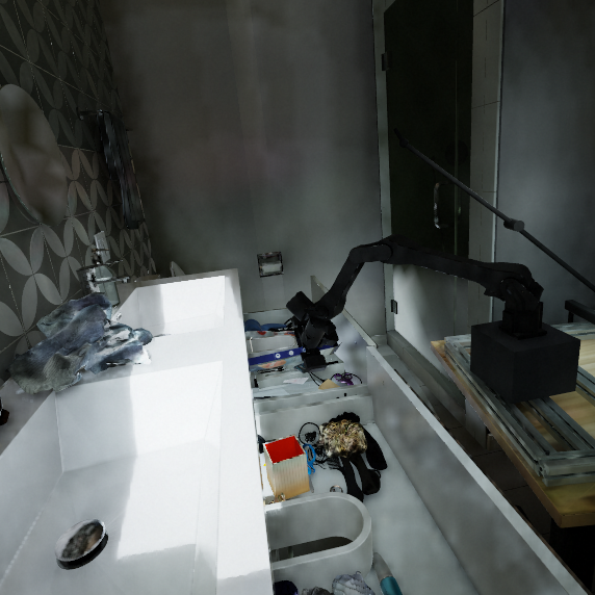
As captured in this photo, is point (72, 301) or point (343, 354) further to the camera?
point (343, 354)

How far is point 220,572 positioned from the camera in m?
0.396

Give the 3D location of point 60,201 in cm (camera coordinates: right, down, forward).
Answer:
(-69.9, -28.5, 119.1)

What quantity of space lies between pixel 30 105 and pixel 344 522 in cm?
127.3

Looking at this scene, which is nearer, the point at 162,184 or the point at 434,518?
the point at 434,518

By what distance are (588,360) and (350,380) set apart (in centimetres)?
59.6

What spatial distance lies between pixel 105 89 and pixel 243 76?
2.424 ft

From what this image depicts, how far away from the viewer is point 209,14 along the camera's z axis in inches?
83.62

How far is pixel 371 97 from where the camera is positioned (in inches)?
93.70

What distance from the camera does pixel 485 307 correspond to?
1600 millimetres

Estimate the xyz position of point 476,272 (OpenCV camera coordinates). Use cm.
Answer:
(36.7, -5.3, 82.0)

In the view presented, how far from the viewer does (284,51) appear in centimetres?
223.4

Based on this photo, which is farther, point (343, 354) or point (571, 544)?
point (343, 354)

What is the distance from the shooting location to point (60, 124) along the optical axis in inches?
51.98

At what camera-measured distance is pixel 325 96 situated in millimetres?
2336

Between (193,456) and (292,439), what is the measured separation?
0.213m

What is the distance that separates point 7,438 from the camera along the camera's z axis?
2.141 feet
